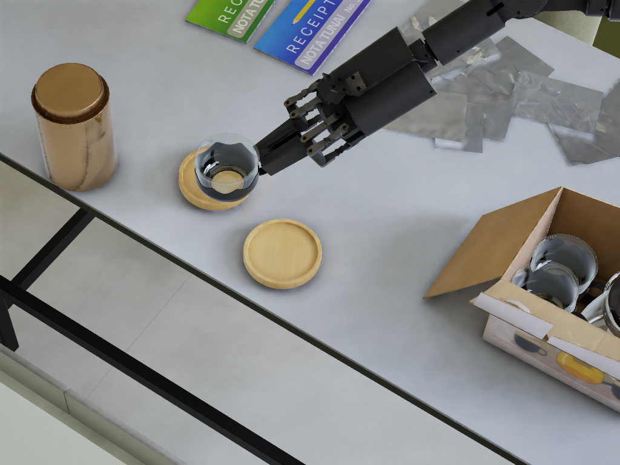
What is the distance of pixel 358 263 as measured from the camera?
144.7 centimetres

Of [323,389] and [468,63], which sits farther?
[323,389]

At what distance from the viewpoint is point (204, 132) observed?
61.04 inches

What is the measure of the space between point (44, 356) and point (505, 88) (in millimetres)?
1013

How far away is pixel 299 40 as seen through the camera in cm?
164.2

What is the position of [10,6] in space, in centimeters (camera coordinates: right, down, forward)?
(-40.8, -30.8, 166.1)

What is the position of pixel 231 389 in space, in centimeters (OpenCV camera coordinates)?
(-13.9, 27.8, 215.7)

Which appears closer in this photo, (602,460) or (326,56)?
(602,460)

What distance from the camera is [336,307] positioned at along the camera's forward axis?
1411 millimetres

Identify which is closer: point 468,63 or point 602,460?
point 602,460

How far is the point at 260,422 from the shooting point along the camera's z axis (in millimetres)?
2123

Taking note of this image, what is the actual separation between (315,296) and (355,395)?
777mm

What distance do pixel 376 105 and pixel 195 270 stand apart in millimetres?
293

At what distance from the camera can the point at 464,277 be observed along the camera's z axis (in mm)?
1369

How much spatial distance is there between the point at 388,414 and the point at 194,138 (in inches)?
31.30

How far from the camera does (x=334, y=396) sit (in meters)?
2.158

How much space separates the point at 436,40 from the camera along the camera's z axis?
1347 millimetres
